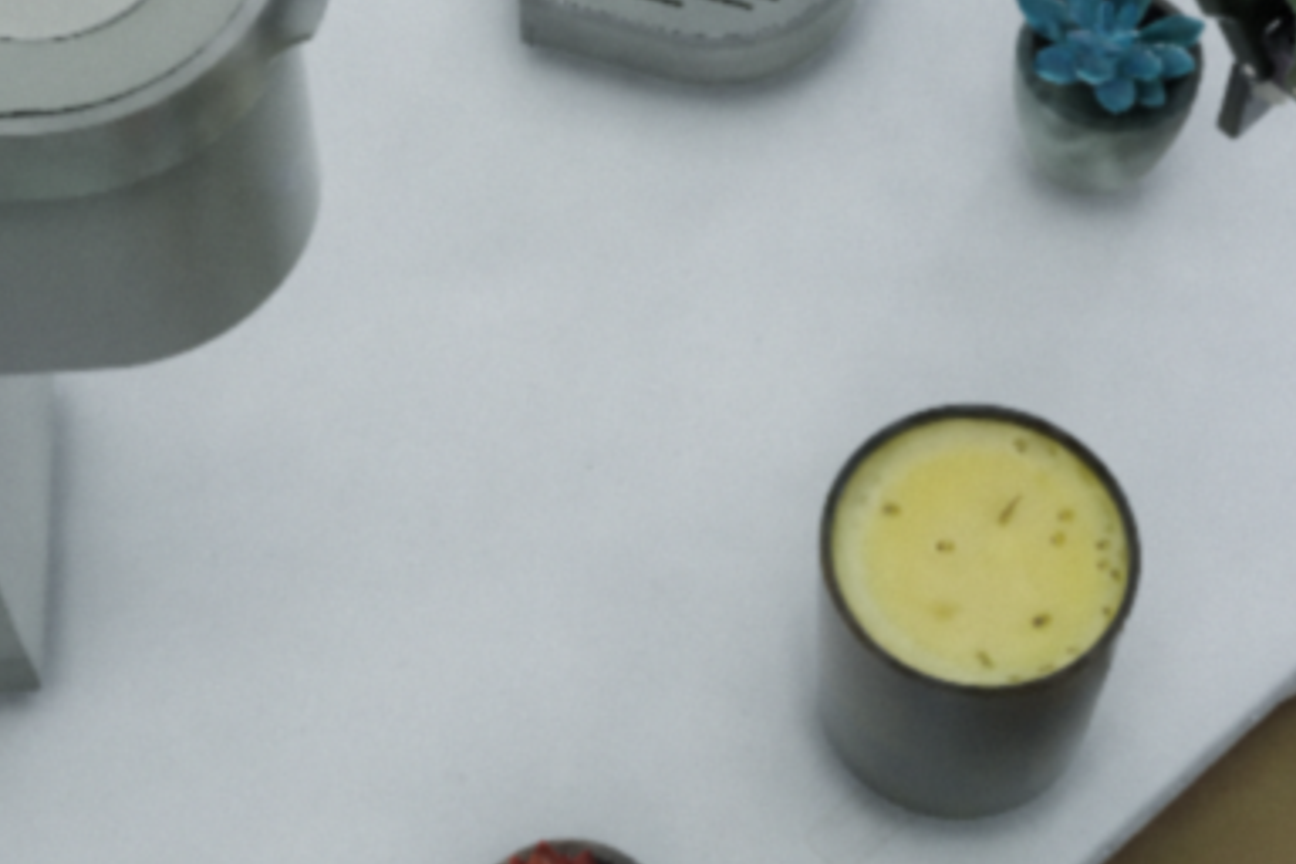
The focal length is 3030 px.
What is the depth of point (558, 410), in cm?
97.3
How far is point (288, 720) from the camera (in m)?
0.913
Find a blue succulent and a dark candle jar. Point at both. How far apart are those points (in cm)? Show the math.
Blue succulent: at (1074, 75), depth ≈ 96.9 cm
Dark candle jar: at (916, 653), depth ≈ 82.4 cm
Difference in the image plane ≈ 17.1 cm
Depth difference = 96.9 - 82.4 = 14.5 cm
Distance = √(difference in the image plane² + depth difference²) = √(17.1² + 14.5²) = 22.4 cm
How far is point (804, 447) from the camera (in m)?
0.966
